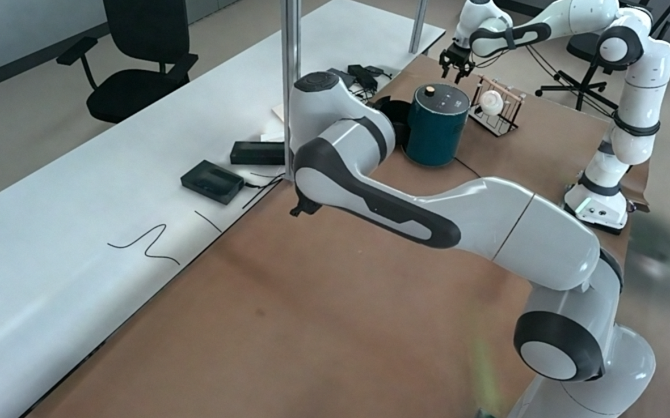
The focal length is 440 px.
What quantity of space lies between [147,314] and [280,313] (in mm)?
380

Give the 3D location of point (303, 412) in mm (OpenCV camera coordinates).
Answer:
(-81, 519, 1129)

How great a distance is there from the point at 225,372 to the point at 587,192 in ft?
4.473

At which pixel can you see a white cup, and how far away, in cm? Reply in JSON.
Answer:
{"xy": [491, 101], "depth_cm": 190.9}

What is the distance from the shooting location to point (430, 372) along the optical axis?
4.005ft

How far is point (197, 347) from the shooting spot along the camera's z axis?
4.033 feet

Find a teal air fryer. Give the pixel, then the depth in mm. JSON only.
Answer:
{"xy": [429, 118], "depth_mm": 1635}

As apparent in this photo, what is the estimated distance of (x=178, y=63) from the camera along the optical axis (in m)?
2.313

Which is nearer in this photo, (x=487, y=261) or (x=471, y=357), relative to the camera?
(x=471, y=357)

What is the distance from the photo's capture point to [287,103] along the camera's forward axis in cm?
146.4

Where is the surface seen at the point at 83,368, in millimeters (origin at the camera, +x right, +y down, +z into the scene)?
(-659, 419, 1166)

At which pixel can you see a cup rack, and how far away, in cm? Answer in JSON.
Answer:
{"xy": [499, 126], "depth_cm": 202.2}

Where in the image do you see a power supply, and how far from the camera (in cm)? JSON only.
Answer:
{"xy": [252, 148], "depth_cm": 176.3}

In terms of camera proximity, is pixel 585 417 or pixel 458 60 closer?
pixel 585 417

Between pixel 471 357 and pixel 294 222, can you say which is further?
pixel 294 222

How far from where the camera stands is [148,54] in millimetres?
2535

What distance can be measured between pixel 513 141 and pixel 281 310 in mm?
1283

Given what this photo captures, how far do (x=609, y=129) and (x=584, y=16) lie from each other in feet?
1.353

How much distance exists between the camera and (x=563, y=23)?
1327 mm

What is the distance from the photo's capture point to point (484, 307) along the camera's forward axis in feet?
4.497

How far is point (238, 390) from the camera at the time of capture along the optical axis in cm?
115.7
